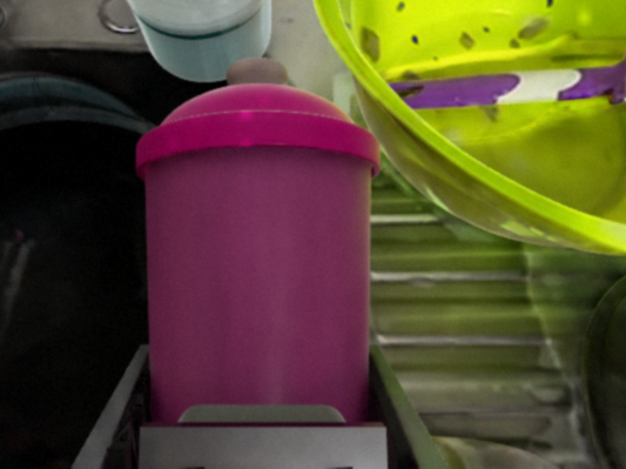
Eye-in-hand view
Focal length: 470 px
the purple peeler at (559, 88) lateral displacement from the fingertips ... right: 159 mm
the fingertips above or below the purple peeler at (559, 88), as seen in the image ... below
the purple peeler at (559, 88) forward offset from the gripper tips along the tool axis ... 121 mm
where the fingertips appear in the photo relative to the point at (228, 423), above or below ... above
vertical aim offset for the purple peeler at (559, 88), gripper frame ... up: 92 mm
